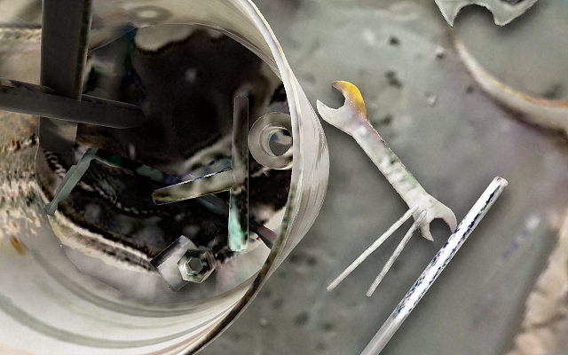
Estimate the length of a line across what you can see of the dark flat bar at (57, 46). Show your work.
True span ≈ 1.5 cm
Endpoints: (40, 44), (87, 51)
Span in the image = √((87 − 40)² + (51 − 44)²) = 48 px
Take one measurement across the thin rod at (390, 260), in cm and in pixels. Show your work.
True span ≈ 4.9 cm
Endpoints: (367, 295), (425, 211)
Span in the image = √((425 − 367)² + (295 − 211)²) = 102 px
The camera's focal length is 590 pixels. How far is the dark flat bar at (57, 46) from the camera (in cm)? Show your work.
Depth = focal length × true span / span in the image = 590 × 1.5 / 48 = 18.4 cm
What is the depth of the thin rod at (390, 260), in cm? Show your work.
Depth = focal length × true span / span in the image = 590 × 4.9 / 102 = 28.3 cm
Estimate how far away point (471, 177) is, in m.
0.281
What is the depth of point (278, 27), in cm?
29.5
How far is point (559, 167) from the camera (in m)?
0.275
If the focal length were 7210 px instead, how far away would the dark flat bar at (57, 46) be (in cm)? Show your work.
Depth = focal length × true span / span in the image = 7210 × 1.5 / 48 = 225.3 cm
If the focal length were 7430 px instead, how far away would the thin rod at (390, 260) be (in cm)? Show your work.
Depth = focal length × true span / span in the image = 7430 × 4.9 / 102 = 356.9 cm
